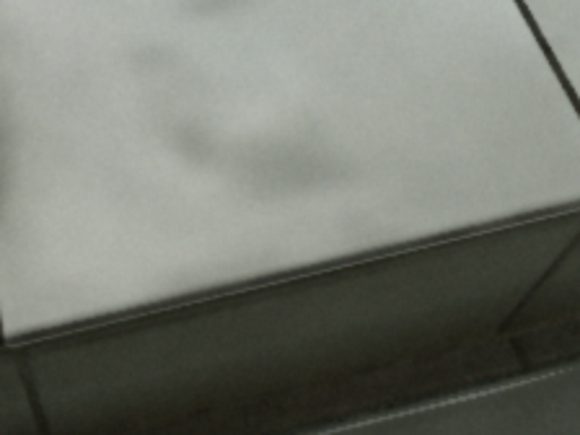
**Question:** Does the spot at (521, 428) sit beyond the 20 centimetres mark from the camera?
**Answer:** Yes

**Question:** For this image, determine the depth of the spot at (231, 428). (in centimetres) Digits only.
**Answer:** 31.7

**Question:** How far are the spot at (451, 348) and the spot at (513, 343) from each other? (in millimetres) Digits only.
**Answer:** 20

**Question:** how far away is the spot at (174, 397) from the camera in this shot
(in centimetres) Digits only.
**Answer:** 29.8

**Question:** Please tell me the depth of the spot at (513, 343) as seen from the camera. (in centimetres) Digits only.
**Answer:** 34.2

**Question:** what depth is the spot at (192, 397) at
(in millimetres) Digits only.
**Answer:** 303

